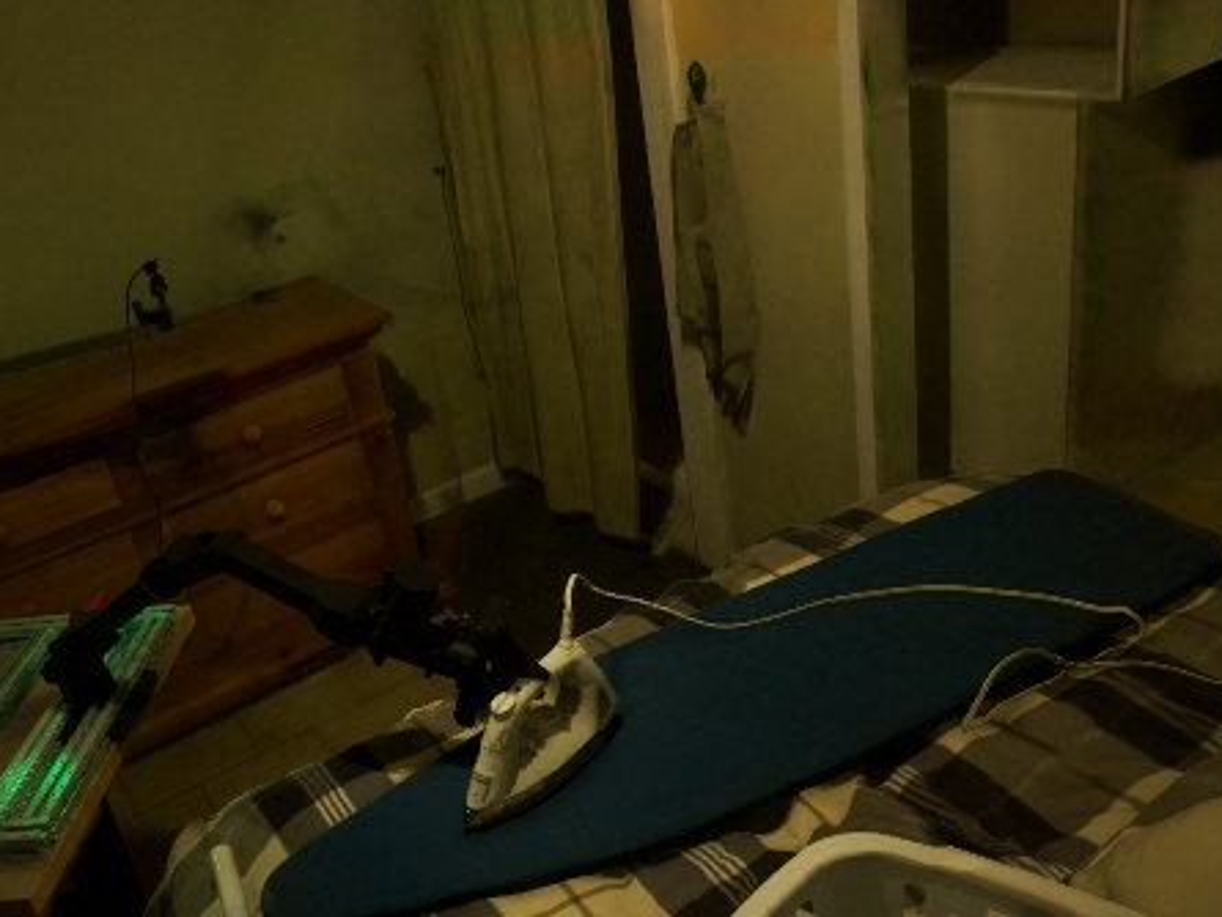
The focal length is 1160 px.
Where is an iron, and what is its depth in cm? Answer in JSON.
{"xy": [517, 759], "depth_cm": 136.9}
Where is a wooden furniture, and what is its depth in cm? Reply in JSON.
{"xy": [275, 424], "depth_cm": 269.5}
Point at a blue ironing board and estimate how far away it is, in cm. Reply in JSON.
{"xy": [899, 676], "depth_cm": 145.8}
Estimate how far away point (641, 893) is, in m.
1.279
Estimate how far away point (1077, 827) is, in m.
1.257
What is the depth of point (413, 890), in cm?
129.4
